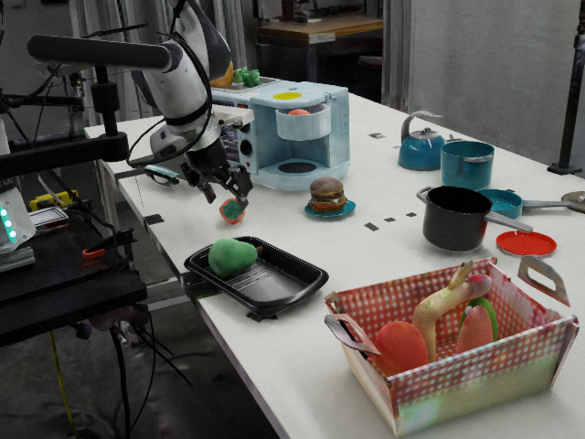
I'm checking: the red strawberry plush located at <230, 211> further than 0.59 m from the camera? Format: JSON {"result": true}
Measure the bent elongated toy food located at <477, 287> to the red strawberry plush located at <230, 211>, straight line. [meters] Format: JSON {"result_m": 0.60}
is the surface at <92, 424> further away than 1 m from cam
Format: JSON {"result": true}
